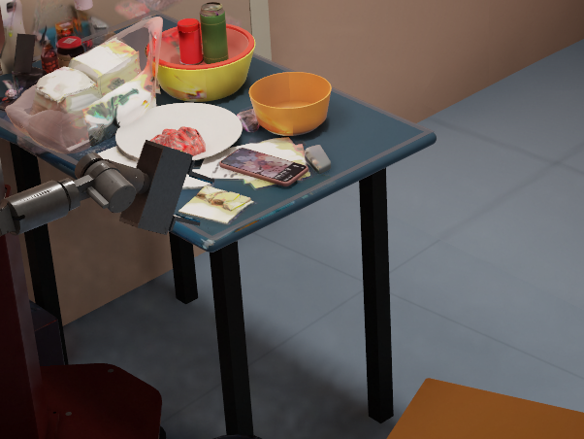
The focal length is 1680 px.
Give the depth of the yellow basin near 212,84 relative to the camera.
[A] 11.5 ft
[B] 23.4 ft
[C] 96.7 ft
[D] 47.5 ft
=> A
Estimate depth: the green can near 210,33.
[A] 11.6 ft
[B] 18.9 ft
=> A
Find which of the surface at 539,303 and the translucent container near 100,115 lies farther from the camera.
[A] the surface at 539,303
[B] the translucent container near 100,115
=> A
I need to know: is the orange bowl near 274,107 over 20 ft from the camera?
[A] No
[B] Yes
=> A
Please report the distance between the lens and the smartphone near 244,164.
[A] 2.7 ft
[B] 5.4 ft
[C] 10.7 ft
[D] 1.4 ft
=> C
